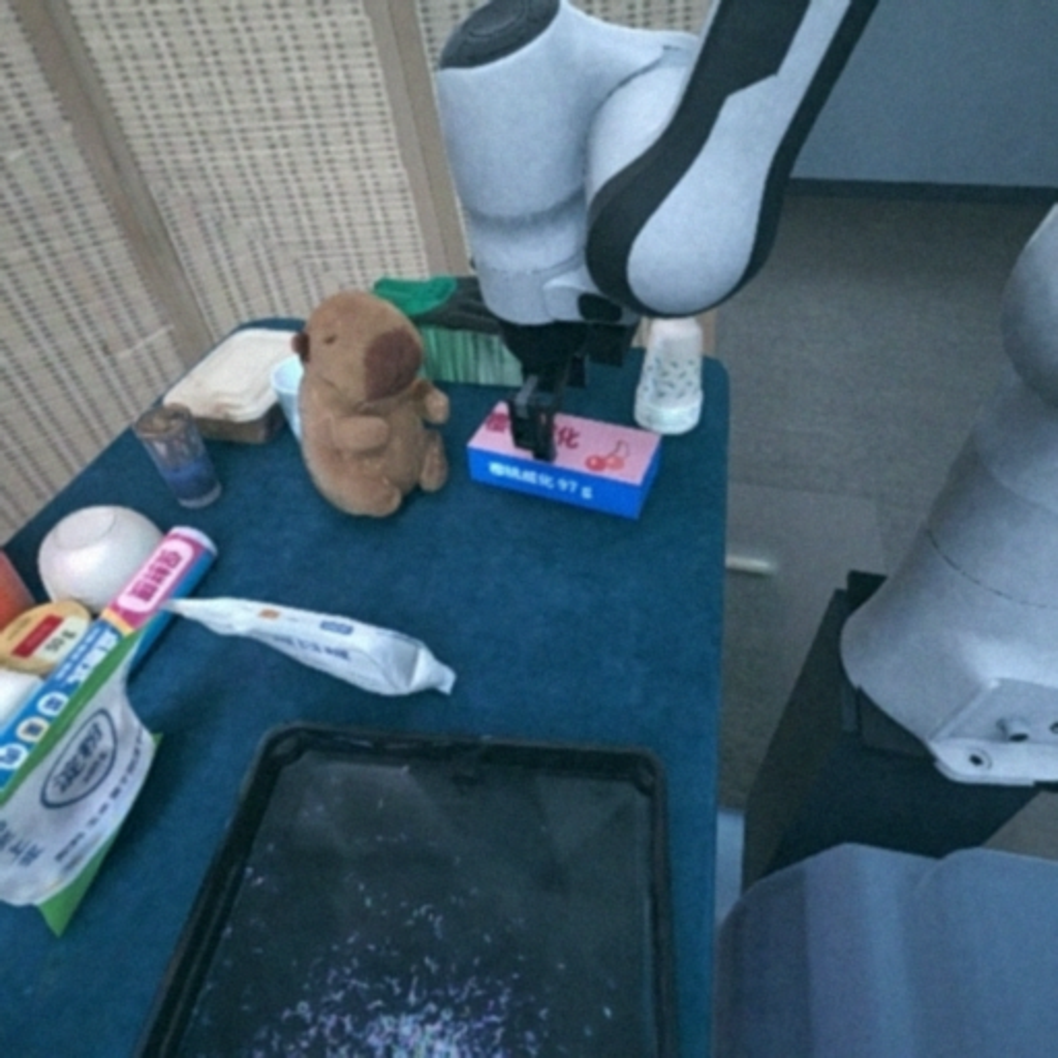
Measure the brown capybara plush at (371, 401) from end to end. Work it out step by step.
True size ≈ 19.7 cm
Endpoints: (362, 291), (382, 516)
Size in pixels = √((382 - 362)² + (516 - 291)²) = 226 px
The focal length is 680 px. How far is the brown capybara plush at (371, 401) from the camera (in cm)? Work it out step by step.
Distance from the camera = focal length · true size / size in pixels = 680 · 19.7 / 226 = 59.3 cm
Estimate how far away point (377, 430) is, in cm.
57.8
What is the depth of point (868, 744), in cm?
47.7
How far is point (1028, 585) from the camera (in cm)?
38.6
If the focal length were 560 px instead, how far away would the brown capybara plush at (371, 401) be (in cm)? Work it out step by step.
Distance from the camera = focal length · true size / size in pixels = 560 · 19.7 / 226 = 48.8 cm
